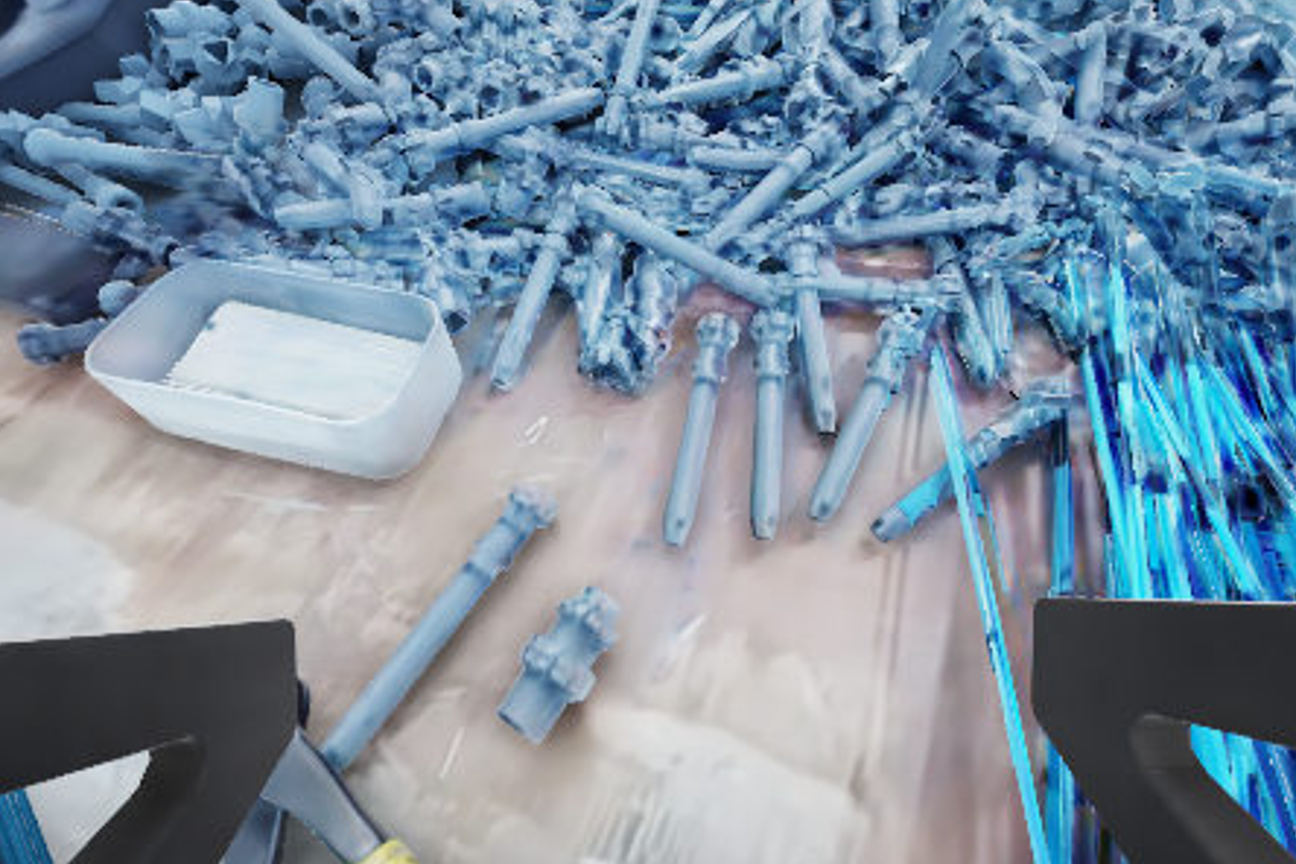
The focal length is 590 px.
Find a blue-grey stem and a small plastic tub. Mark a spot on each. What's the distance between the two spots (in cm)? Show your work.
Blue-grey stem: at (710, 340), depth ≈ 24.4 cm
Small plastic tub: at (170, 316), depth ≈ 23.8 cm
Offset in the image plane ≈ 21.9 cm
Depth offset = 24.4 - 23.8 = 0.6 cm
Total distance = √(offset in the image plane² + depth offset²) = √(21.9² + 0.6²) = 21.9 cm
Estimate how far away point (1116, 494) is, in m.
0.167
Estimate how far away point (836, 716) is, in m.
0.175
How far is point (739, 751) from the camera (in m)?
0.169
